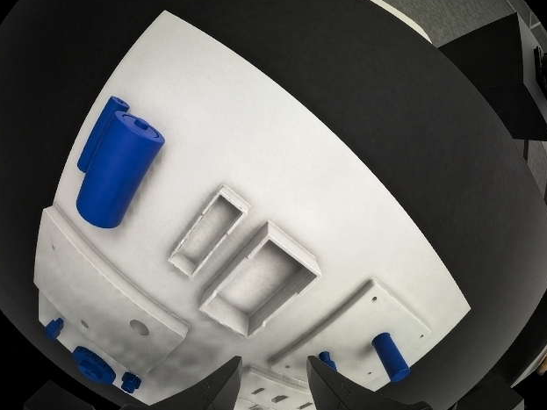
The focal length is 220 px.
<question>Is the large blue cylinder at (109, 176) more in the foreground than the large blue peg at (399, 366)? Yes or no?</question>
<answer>yes</answer>
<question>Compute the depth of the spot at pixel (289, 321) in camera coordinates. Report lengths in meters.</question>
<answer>0.147 meters</answer>
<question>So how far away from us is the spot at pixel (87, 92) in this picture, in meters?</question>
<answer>0.109 meters</answer>
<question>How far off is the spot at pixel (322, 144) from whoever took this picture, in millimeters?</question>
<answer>120 millimeters</answer>
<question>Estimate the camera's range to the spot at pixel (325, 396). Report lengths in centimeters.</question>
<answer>7.3 centimeters</answer>
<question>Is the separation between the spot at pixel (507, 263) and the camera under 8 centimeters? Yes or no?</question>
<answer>no</answer>
